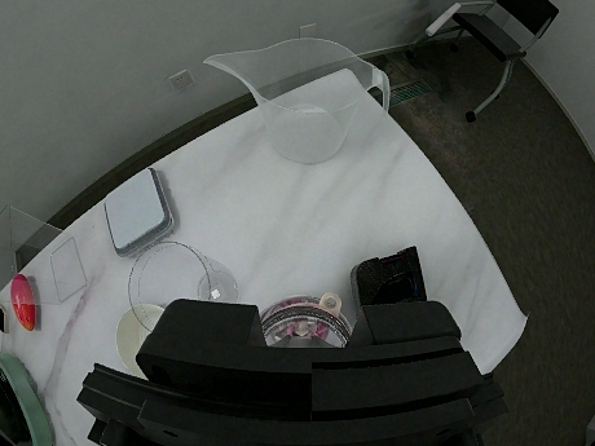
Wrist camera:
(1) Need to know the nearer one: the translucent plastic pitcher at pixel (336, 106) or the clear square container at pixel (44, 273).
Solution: The clear square container is nearer the lens.
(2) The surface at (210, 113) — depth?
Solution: Around 123.6 centimetres.
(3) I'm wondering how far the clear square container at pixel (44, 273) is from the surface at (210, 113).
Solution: About 120.8 centimetres, straight-line.
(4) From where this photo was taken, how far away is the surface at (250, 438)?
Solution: It's 2.4 centimetres away.
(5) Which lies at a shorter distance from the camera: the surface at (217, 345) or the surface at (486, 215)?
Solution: It's the surface at (217, 345).
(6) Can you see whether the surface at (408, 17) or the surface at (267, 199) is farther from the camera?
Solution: Farther: the surface at (408, 17)
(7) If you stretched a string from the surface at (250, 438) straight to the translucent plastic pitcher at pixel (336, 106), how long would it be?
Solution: It's about 44.1 centimetres.
